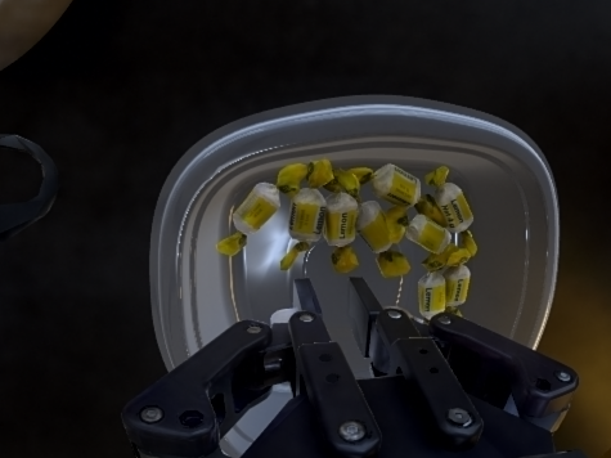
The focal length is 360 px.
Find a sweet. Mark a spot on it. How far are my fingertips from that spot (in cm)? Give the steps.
Where the fingertips would meet: pixel (328, 296), depth ~ 17.0 cm
Sweet: pixel (342, 257), depth ~ 16.9 cm
Ahead = object depth - fingertip depth = 16.9 - 17.0 = -0.1 cm
Right of the fingertips ~ 0.7 cm
Down from the fingertips ~ -1.8 cm
Straight-line distance = sqrt(ahead**2 + right**2 + down**2) = sqrt((-0.1)**2 + 0.7**2 + (-1.8)**2) = 1.9 cm
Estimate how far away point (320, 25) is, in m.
0.143
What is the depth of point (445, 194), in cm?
15.8
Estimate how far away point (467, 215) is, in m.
0.159
